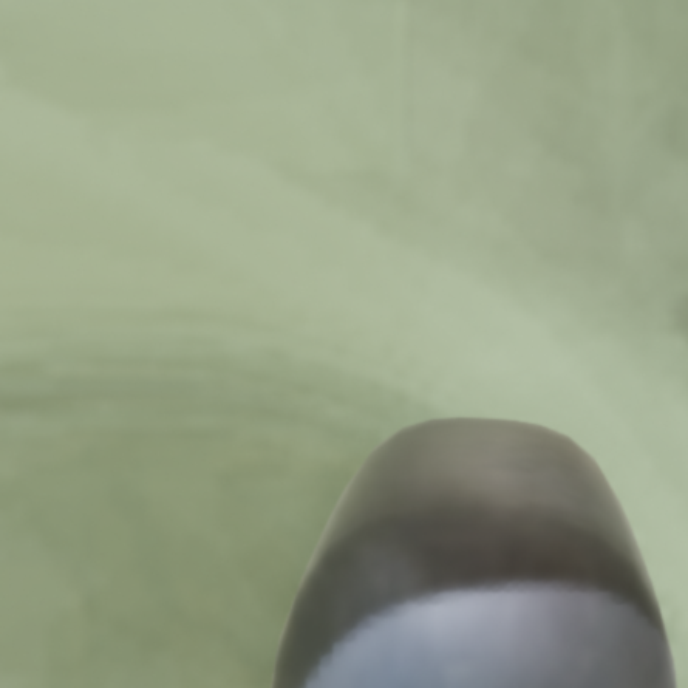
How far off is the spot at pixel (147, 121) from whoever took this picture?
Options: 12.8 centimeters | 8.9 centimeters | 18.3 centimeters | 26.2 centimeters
8.9 centimeters

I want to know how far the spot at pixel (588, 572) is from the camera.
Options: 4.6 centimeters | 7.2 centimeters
7.2 centimeters

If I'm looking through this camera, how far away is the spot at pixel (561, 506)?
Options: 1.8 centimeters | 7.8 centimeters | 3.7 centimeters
7.8 centimeters

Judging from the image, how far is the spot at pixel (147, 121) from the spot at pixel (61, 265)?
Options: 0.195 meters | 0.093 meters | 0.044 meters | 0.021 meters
0.044 meters

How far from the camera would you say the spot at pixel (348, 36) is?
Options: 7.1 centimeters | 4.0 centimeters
7.1 centimeters

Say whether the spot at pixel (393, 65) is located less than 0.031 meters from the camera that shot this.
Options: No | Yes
No

